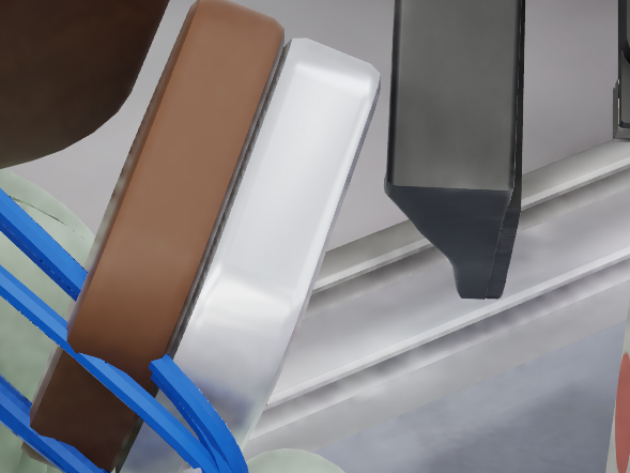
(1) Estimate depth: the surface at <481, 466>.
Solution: Maybe 34.4 in.
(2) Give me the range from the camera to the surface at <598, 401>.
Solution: Roughly 35.3 in from the viewpoint.
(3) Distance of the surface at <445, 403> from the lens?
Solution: The surface at <445, 403> sits about 35.1 in away.
